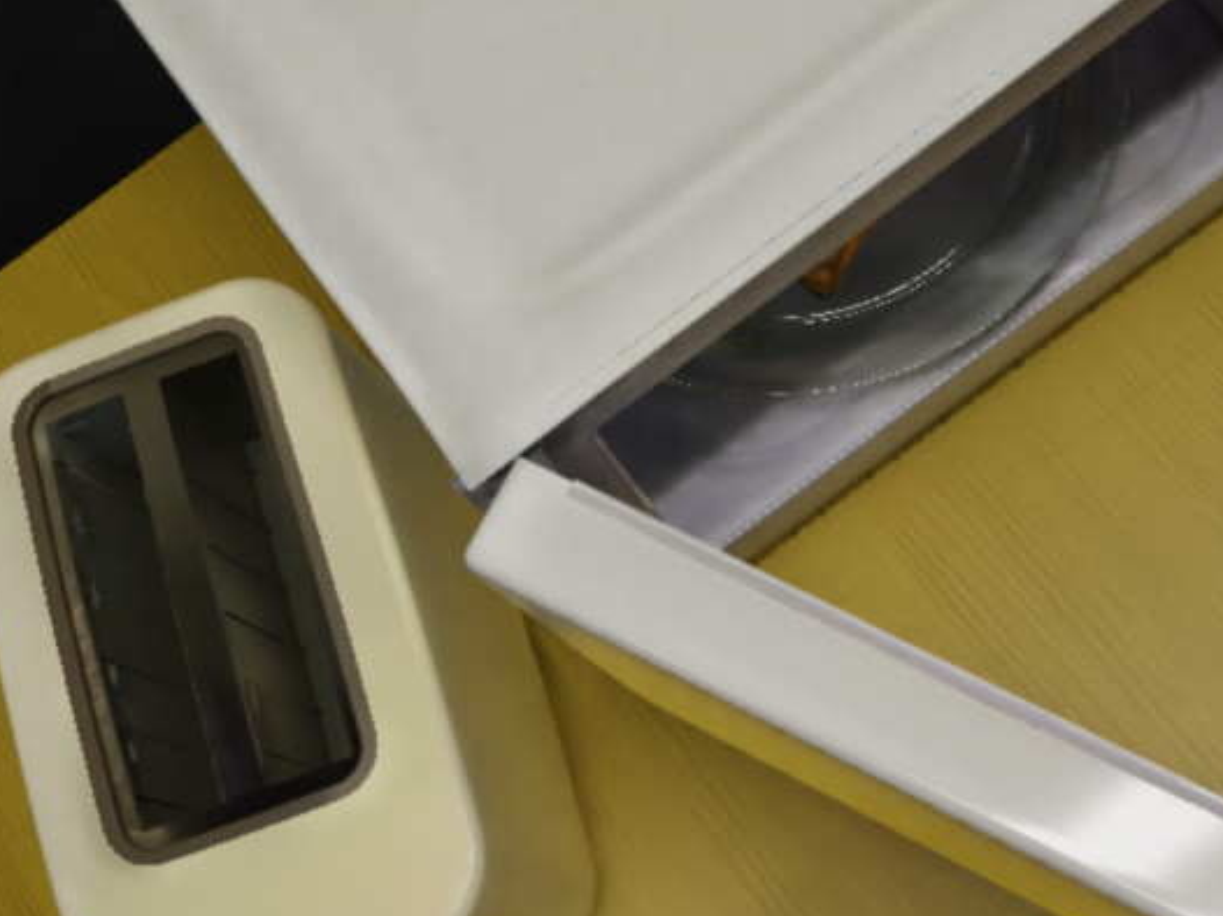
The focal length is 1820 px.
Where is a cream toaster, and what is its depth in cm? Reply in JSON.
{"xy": [254, 647], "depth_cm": 57.3}
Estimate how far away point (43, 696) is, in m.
0.550
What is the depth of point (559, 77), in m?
0.471
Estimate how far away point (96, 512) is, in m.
0.595
